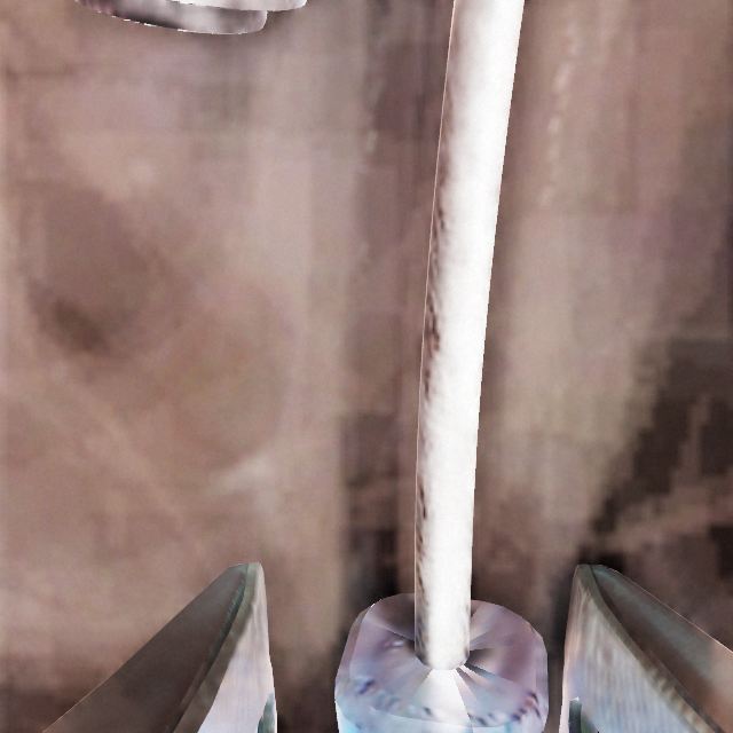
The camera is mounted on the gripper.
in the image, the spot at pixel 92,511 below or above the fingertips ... Above
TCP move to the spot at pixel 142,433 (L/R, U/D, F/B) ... Left 0.027 m, up 0.016 m, forward 0.010 m
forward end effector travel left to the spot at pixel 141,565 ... 0.009 m
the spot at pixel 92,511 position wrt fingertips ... Left 0.033 m, up 0.006 m, forward 0.011 m
